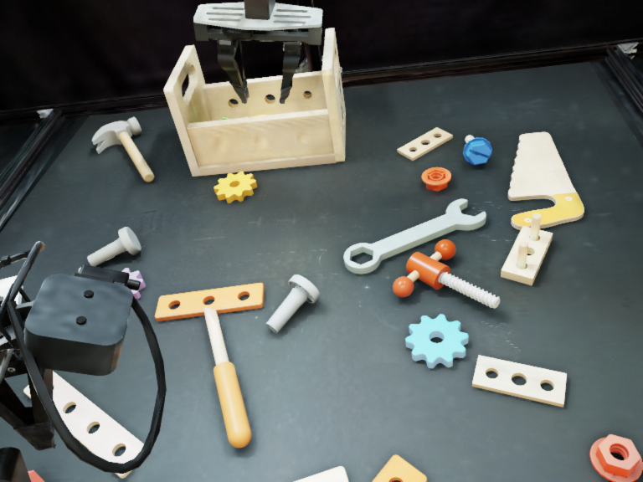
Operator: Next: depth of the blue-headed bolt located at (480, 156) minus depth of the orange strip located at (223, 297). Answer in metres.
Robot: 0.098
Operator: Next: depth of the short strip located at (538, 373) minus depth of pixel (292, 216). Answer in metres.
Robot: -0.206
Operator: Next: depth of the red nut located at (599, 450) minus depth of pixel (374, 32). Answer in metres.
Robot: -0.445
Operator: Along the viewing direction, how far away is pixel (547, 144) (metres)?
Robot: 0.696
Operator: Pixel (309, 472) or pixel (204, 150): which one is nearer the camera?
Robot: pixel (309, 472)
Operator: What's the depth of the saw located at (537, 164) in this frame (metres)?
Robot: 0.669
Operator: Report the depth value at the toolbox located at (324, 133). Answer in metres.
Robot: 0.717
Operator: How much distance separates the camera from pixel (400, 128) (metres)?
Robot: 0.782
